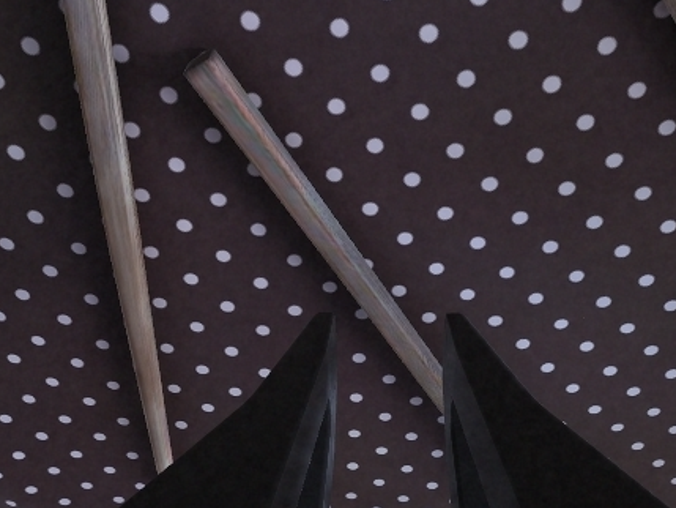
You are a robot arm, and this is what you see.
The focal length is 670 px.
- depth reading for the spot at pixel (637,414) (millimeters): 196
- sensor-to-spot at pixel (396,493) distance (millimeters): 225
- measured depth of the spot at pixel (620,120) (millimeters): 138
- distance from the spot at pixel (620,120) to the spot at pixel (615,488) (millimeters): 95
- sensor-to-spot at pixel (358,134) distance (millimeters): 143
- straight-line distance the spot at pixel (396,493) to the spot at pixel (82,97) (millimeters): 159
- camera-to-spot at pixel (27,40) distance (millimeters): 136
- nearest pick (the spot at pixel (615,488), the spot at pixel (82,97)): spot at pixel (615,488)
